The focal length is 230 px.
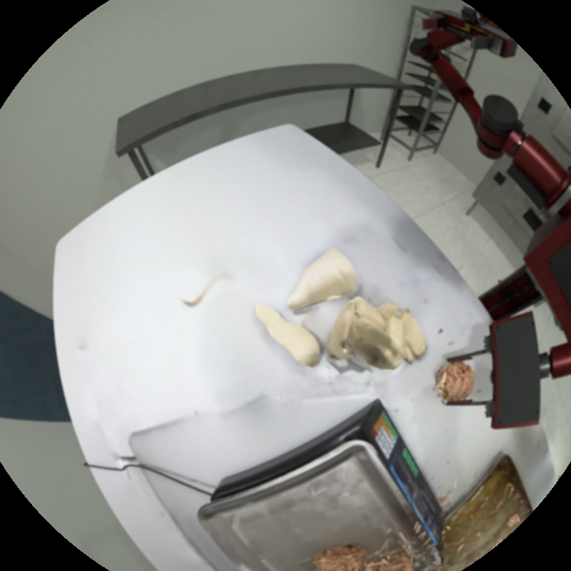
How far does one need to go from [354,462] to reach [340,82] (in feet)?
5.536

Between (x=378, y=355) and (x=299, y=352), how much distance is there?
4.73 inches

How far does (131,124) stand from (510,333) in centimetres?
163.4

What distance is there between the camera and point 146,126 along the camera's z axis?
2.631 feet

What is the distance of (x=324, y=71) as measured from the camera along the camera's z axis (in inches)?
45.50

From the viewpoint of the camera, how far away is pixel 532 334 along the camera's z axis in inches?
7.08

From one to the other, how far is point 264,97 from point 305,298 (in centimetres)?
112.3

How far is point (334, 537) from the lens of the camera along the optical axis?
16.1 centimetres

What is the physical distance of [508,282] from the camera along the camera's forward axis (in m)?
0.556

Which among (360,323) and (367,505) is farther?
(360,323)

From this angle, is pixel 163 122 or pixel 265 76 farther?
pixel 265 76

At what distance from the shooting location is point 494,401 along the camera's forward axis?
20.1 cm

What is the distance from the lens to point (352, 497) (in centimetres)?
19.0

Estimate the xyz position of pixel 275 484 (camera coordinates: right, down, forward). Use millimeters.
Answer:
(-11, 222, 191)

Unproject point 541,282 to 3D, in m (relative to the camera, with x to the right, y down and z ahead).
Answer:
(0.578, -0.006, 0.288)

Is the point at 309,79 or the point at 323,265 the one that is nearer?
the point at 323,265

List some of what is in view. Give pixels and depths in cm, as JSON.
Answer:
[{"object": "metal scale pan", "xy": [349, 482], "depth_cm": 20.0}, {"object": "shredded filling ball", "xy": [451, 385], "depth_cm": 27.1}, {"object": "pale dough roll", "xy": [276, 328], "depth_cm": 37.1}, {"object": "flat pale dough slab", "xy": [326, 274], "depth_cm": 41.7}]

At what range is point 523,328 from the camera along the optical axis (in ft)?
0.639
